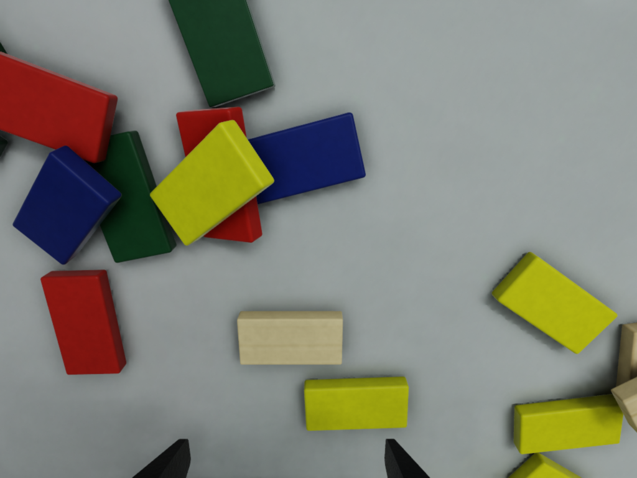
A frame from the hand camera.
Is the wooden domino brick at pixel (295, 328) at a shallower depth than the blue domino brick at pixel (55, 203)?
No.
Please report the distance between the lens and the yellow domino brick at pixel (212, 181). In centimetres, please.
11.6
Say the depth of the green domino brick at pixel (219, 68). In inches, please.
4.7
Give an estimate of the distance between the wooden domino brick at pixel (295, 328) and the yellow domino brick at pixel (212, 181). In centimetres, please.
6.4
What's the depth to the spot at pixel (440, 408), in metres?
0.171
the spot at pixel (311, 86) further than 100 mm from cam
Yes.
